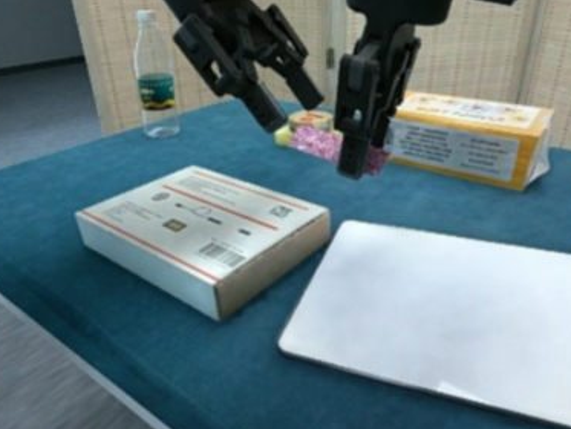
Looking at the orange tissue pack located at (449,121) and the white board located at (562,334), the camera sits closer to the white board.
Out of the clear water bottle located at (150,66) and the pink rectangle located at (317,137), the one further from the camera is the clear water bottle.
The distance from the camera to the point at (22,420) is 115.5 cm.
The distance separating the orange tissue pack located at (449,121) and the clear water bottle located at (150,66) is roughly 48.4 cm.
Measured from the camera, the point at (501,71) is 115.4 cm away.
